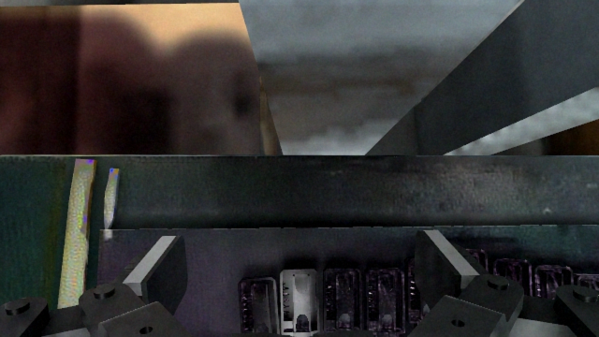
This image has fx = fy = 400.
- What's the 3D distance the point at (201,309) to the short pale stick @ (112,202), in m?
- 0.069 metres.
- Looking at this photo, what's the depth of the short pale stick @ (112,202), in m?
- 0.200 metres.
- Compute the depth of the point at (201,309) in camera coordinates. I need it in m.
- 0.192 metres.
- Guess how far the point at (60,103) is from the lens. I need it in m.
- 0.585 metres.
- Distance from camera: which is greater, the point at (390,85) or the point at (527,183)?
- The point at (390,85).
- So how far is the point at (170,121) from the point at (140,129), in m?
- 0.045 metres.
